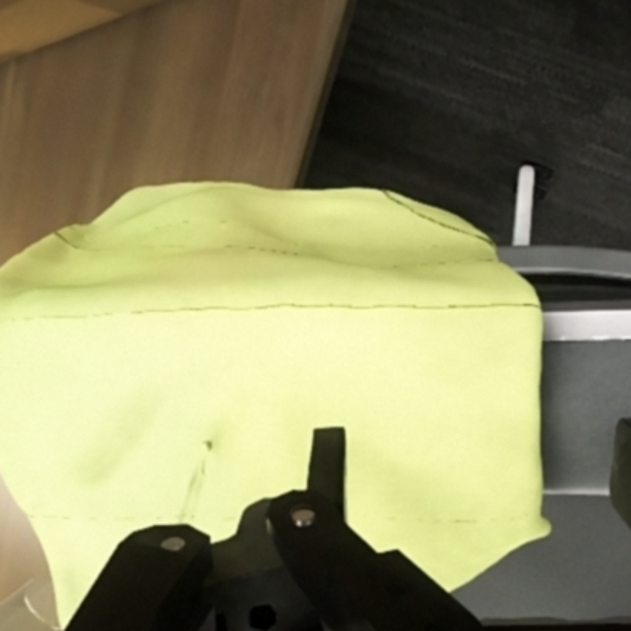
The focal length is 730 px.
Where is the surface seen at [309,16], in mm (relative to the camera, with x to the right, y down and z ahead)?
(-3, -193, 499)

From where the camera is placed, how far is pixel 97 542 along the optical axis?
0.218 metres

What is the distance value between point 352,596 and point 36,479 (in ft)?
0.511

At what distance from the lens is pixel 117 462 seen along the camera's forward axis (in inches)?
8.38

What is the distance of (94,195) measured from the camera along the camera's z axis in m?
0.560

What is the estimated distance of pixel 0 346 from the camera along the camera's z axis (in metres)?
0.214

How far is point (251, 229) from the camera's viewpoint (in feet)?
0.892

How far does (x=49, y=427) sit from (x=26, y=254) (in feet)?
0.221

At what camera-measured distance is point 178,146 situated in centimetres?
53.8

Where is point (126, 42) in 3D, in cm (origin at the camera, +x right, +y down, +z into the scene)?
(-12.8, -18.4, 52.8)

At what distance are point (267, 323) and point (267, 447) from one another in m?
0.035

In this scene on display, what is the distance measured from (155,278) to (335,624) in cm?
14.3

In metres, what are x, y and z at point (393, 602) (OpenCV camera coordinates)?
(0.009, 0.035, 0.085)

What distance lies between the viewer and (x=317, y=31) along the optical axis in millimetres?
500

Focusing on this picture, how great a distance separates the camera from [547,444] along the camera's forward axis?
190 mm

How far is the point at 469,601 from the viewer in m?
0.746
